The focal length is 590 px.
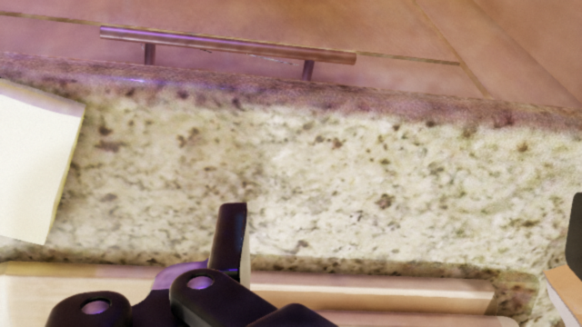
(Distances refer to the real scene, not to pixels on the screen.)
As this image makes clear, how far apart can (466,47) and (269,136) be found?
307 mm

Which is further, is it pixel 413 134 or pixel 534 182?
pixel 534 182

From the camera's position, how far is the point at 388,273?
1.676ft

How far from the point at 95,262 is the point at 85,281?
0.058 feet

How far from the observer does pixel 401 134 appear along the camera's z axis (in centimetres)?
42.8

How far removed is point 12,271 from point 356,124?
0.282 m

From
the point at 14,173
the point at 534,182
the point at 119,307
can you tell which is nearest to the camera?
the point at 119,307

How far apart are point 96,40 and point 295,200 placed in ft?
0.715

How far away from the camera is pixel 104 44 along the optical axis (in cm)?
49.1

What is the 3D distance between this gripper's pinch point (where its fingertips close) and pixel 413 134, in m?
0.266

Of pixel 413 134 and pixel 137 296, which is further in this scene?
pixel 137 296

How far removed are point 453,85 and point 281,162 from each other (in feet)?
0.668

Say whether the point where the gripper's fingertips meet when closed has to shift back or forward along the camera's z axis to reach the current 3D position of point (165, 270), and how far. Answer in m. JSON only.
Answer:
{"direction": "back", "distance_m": 0.045}

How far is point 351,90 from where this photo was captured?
1.389 ft

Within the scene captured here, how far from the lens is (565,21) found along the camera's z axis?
0.583 meters

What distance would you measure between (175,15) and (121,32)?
0.126 metres

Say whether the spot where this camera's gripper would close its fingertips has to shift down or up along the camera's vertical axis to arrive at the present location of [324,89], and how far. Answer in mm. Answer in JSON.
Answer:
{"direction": "up", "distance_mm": 66}

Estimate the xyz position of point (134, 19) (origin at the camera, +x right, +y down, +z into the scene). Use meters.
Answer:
(-0.144, -0.132, 0.538)

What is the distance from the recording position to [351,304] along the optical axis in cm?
50.4

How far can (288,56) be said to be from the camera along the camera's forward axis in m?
0.470

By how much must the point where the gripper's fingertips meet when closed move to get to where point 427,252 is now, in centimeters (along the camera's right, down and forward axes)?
(8.5, 6.2, 32.9)

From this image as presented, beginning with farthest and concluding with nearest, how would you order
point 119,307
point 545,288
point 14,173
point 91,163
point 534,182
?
1. point 545,288
2. point 534,182
3. point 91,163
4. point 14,173
5. point 119,307

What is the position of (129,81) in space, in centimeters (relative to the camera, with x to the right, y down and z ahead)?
(-10.7, -5.4, 38.7)

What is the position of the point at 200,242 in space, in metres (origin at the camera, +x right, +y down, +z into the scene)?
(-0.072, 0.063, 0.467)

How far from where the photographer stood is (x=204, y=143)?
0.413 m

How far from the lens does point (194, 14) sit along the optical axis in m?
0.574
